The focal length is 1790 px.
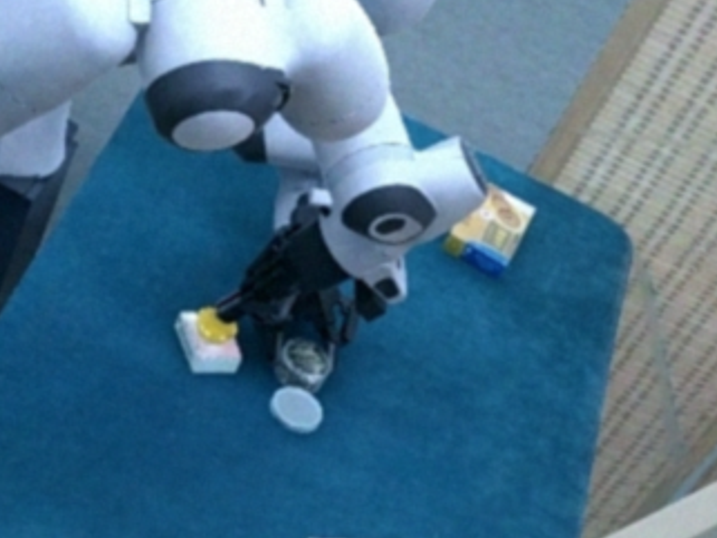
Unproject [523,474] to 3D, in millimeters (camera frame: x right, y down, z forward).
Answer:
(194, 241, 2115)

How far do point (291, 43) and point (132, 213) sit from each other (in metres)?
0.729

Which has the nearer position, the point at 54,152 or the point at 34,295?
the point at 34,295

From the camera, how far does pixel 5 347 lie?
6.346 feet

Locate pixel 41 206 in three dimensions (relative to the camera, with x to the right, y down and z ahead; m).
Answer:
(-0.392, -0.078, 2.206)

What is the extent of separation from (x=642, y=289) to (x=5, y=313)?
106.9cm

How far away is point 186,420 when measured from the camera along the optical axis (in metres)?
1.962

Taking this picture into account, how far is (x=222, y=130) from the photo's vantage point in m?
1.440

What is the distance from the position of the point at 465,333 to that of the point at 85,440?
0.575m

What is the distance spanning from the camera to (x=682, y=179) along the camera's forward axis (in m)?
2.550

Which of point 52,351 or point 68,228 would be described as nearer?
point 52,351

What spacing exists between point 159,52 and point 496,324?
0.956m

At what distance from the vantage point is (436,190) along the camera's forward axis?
1.830 m

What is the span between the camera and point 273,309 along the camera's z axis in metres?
1.933

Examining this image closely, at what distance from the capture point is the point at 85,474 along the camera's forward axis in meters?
1.850

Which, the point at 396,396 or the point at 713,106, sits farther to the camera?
the point at 713,106

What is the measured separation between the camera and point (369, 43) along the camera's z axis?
1.541 meters
